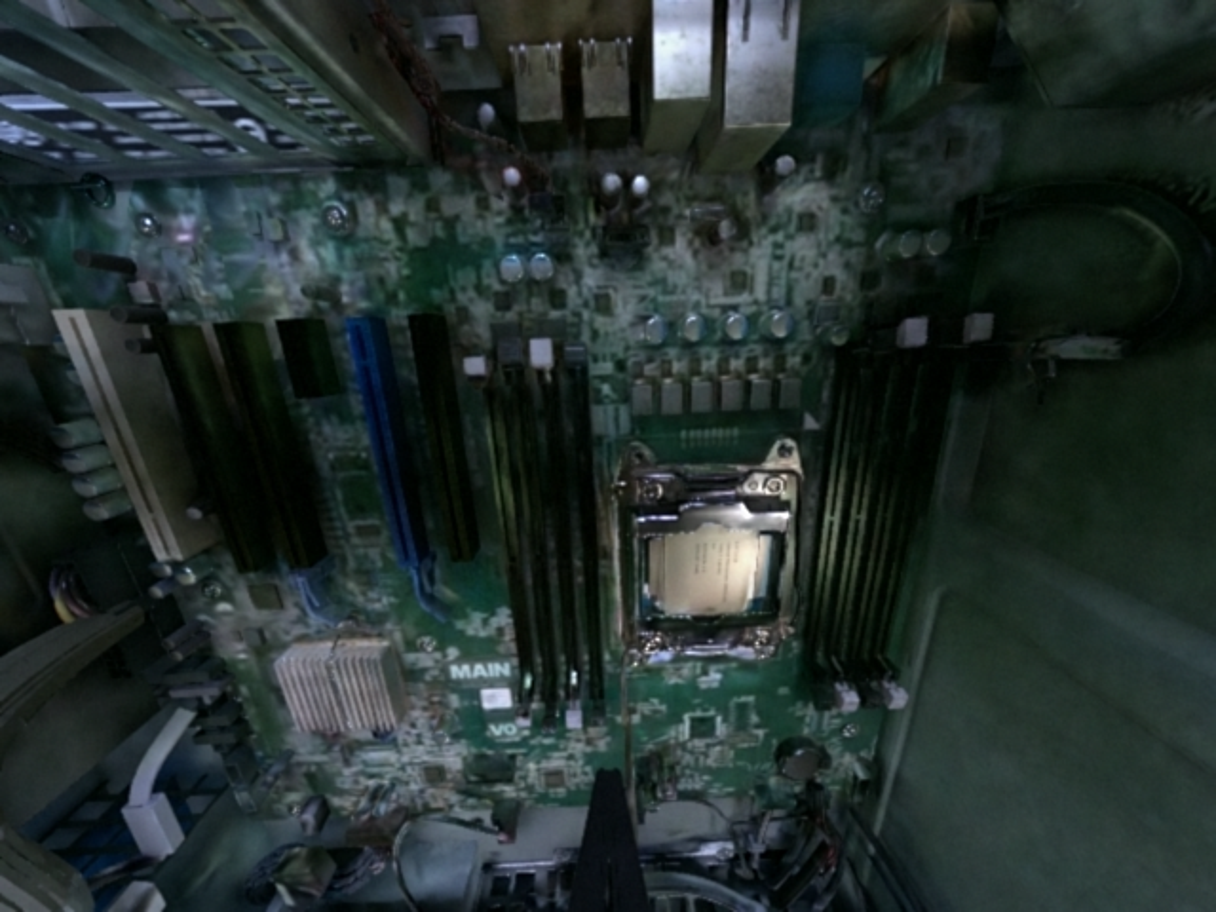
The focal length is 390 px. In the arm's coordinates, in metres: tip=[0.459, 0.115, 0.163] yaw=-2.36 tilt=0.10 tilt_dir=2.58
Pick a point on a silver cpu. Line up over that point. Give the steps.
Silver cpu: pixel (688, 588)
Spot straight below the gripper: (605, 602)
Error right in the picture ≈ 0.033 m
Error up in the picture ≈ 0.011 m
Picture right, in the arm's axes = (cos(yaw), sin(yaw)) = (cos(-2.36), sin(-2.36)) = (-0.710, -0.704)
Picture up, in the arm's axes = (-sin(yaw), cos(yaw)) = (0.704, -0.710)
Move = error right × picture right + error up × picture up = 0.033 × (-0.710, -0.704) + 0.011 × (0.704, -0.710) = (-0.016, -0.031) m
Target = tip + move = (0.459, 0.115) + (-0.016, -0.031) = (0.443, 0.084) m
Distance to move = √((-0.016)² + (-0.031)²) = 0.035 m
Lined up to begin with (within 0.02 m)? 0.035 ≥ 0.02, so no
